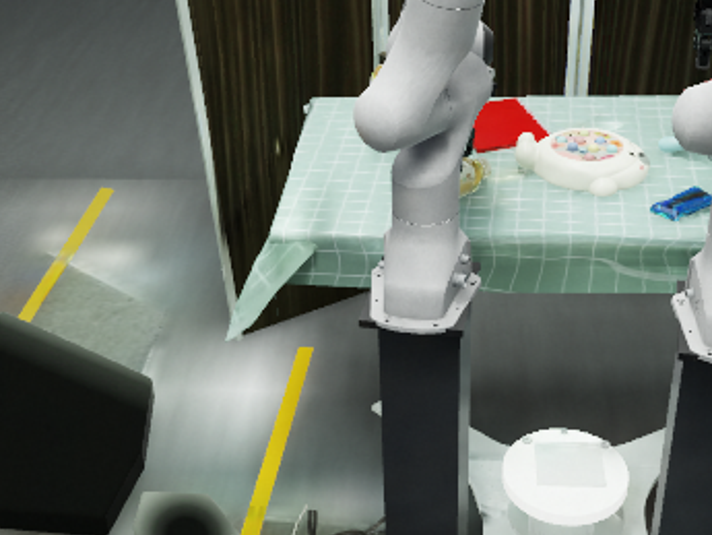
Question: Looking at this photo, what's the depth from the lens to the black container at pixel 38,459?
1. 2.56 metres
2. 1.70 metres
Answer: 1

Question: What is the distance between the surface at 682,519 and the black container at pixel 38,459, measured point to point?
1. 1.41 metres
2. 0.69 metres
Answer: 1

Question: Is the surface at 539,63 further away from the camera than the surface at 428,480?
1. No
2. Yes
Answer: 2

